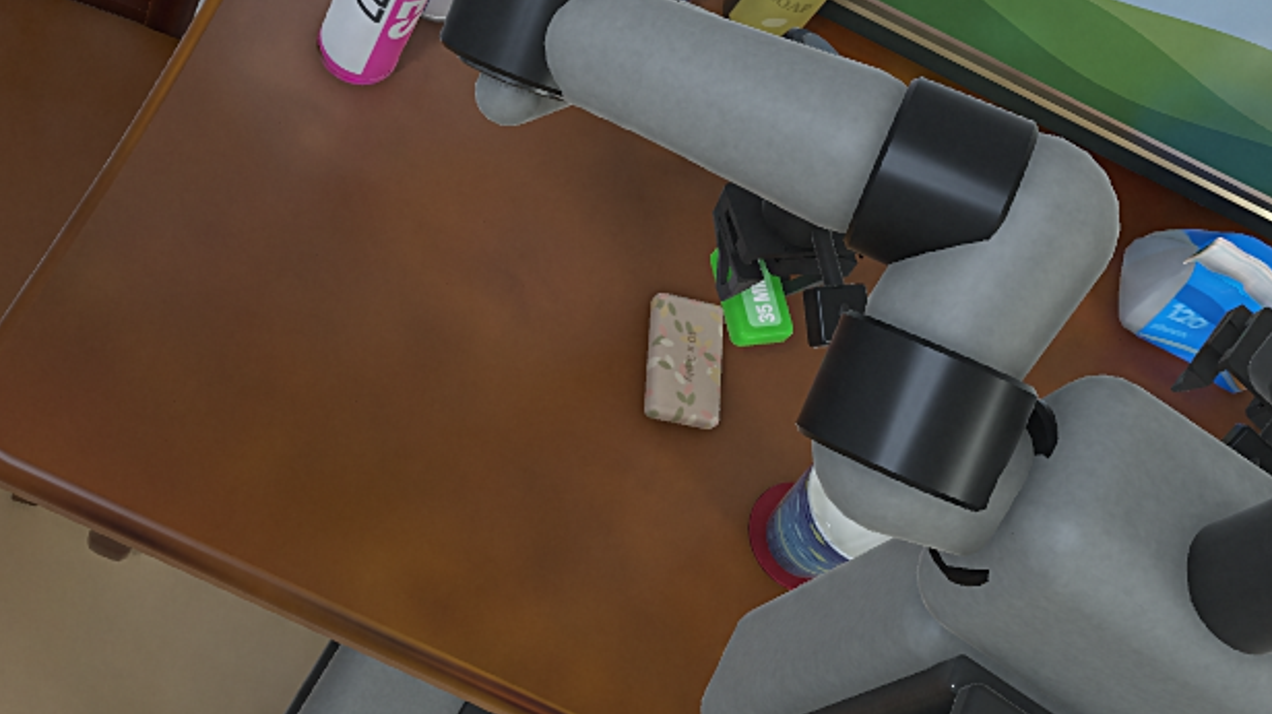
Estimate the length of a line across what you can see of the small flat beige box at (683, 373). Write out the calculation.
Actual size ~ 10.2 cm
Opposite edges: (680, 422), (688, 299)
Size in the image = sqrt((688 - 680)**2 + (422 - 299)**2) = 123 px
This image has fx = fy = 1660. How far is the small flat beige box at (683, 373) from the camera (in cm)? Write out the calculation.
Distance = focal length * actual size / size in the image = 1660 * 10.2 / 123 = 137.7 cm
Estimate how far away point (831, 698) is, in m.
0.914
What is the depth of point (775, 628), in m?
1.003
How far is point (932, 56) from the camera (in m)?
1.535
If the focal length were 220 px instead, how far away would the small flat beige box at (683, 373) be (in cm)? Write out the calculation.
Distance = focal length * actual size / size in the image = 220 * 10.2 / 123 = 18.2 cm
